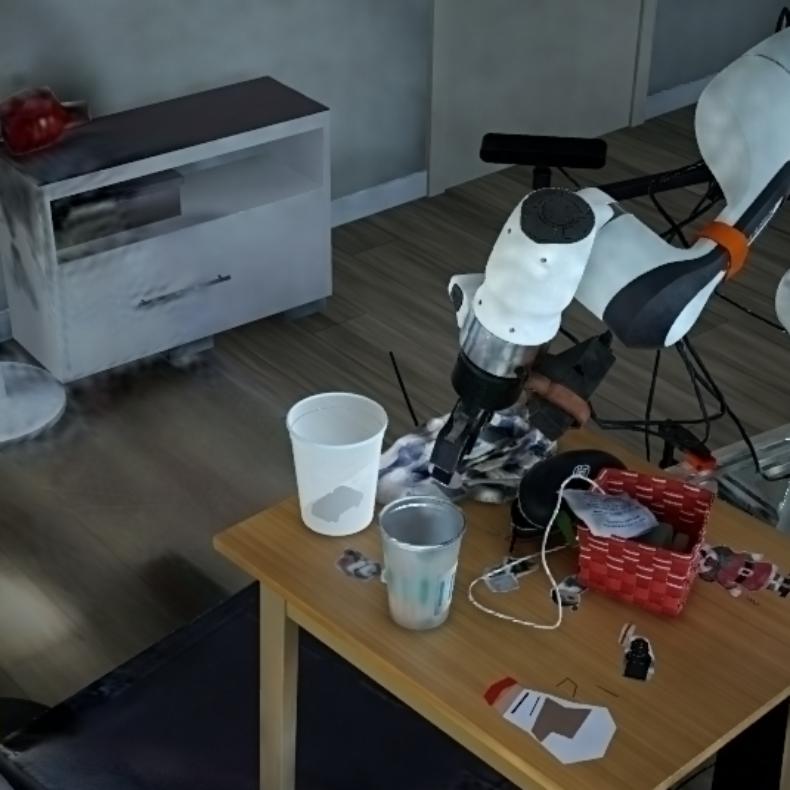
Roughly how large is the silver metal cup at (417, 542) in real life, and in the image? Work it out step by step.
Physical size ~ 14.5 cm
Opposite edges: (400, 625), (427, 494)
Apparent size = sqrt((427 - 400)**2 + (625 - 494)**2) = 134 px
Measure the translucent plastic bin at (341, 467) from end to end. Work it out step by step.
Physical size ~ 16.8 cm
Opposite edges: (336, 392), (336, 536)
Apparent size = 536 - 392 = 144 px
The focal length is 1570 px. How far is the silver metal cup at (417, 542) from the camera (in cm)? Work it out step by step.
Depth = focal length * physical size / apparent size = 1570 * 14.5 / 134 = 169.9 cm
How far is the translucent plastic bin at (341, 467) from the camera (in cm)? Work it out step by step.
Depth = focal length * physical size / apparent size = 1570 * 16.8 / 144 = 183.2 cm
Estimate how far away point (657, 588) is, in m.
1.70
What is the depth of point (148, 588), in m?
3.26
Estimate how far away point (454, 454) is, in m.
1.59
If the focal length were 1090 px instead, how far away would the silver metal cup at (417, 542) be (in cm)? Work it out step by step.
Depth = focal length * physical size / apparent size = 1090 * 14.5 / 134 = 117.9 cm
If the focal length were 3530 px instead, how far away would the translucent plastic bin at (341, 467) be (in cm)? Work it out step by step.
Depth = focal length * physical size / apparent size = 3530 * 16.8 / 144 = 411.8 cm
